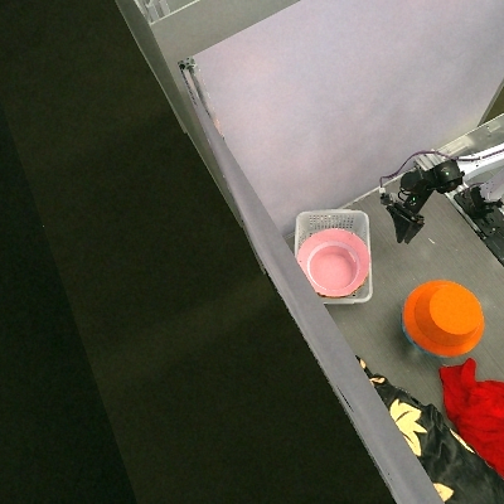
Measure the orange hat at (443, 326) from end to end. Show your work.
Physical size ≈ 22.9 cm
Edges: (443, 281), (443, 356)
Apparent size = 356 - 281 = 75 px
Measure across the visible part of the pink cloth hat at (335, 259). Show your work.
Physical size ≈ 23.1 cm
Edges: (318, 233), (354, 289)
Apparent size = √((354 - 318)² + (289 - 233)²) = 67 px
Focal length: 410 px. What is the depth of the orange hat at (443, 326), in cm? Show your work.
Depth = focal length · physical size / apparent size = 410 · 22.9 / 75 = 125.2 cm
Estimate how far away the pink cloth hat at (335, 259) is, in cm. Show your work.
Depth = focal length · physical size / apparent size = 410 · 23.1 / 67 = 141.4 cm
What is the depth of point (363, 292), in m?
1.44
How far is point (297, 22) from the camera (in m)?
0.83
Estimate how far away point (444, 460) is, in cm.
104.7
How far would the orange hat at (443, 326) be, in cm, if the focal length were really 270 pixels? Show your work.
Depth = focal length · physical size / apparent size = 270 · 22.9 / 75 = 82.4 cm
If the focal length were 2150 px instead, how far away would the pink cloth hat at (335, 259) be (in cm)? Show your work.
Depth = focal length · physical size / apparent size = 2150 · 23.1 / 67 = 741.3 cm
